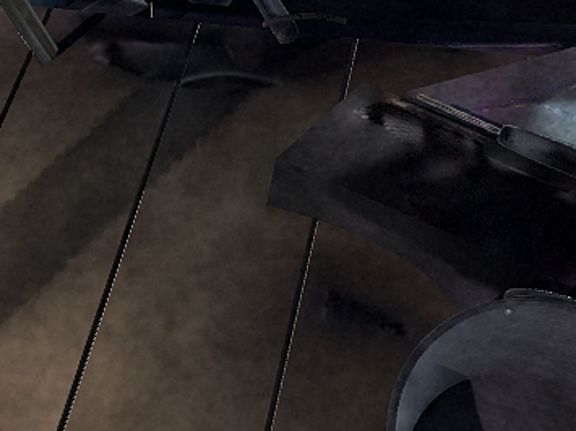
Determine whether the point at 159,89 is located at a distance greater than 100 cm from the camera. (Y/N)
N
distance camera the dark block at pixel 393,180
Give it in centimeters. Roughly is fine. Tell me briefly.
Roughly 67 cm.
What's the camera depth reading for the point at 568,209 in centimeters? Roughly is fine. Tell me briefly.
Maybe 64 cm.
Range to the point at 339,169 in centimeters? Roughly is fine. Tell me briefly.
68 cm or so.
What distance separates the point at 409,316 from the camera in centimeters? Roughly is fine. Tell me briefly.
Roughly 70 cm.
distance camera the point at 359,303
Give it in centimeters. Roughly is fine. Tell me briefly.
Roughly 71 cm from the viewpoint.
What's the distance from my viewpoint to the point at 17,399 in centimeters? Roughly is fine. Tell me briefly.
The camera is 71 cm from the point at 17,399.
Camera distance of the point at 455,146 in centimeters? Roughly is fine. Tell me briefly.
Approximately 67 cm.
